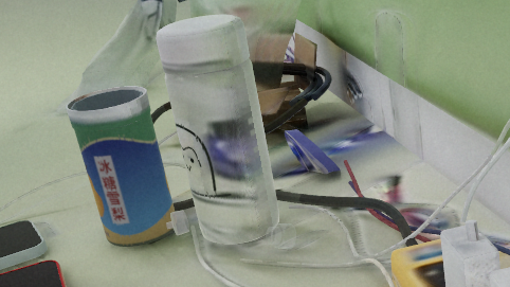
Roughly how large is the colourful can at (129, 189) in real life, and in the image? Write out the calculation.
True span ≈ 9.8 cm
Endpoints: (115, 132), (143, 244)
Span in the image = √((143 − 115)² + (244 − 132)²) = 115 px
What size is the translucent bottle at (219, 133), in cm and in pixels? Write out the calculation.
True span ≈ 13.9 cm
Endpoints: (208, 72), (240, 243)
Span in the image = √((240 − 208)² + (243 − 72)²) = 174 px
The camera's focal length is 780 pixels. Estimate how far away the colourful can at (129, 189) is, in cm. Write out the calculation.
Distance from the camera = focal length × true span ÷ span in the image = 780 × 9.8 ÷ 115 = 66.5 cm
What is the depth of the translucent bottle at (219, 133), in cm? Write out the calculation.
Distance from the camera = focal length × true span ÷ span in the image = 780 × 13.9 ÷ 174 = 62.3 cm
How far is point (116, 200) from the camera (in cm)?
63.6
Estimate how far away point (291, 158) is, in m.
0.80
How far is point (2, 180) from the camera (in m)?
0.85
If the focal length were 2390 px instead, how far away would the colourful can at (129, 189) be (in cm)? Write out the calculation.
Distance from the camera = focal length × true span ÷ span in the image = 2390 × 9.8 ÷ 115 = 203.7 cm
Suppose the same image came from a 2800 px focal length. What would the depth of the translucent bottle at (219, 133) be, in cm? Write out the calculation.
Distance from the camera = focal length × true span ÷ span in the image = 2800 × 13.9 ÷ 174 = 223.7 cm
